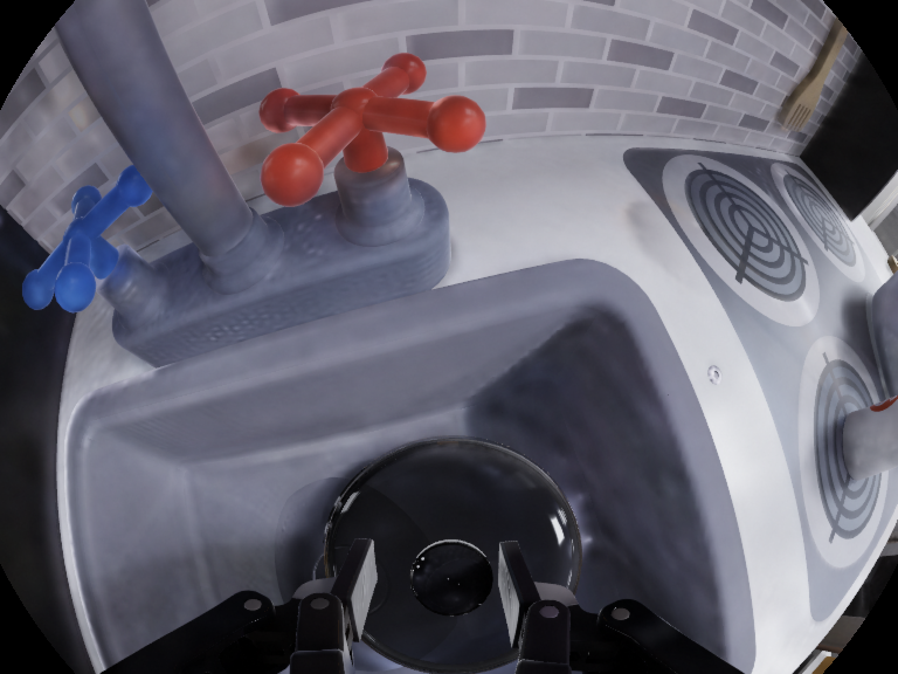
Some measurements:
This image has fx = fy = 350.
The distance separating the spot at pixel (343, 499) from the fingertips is 2 inches.
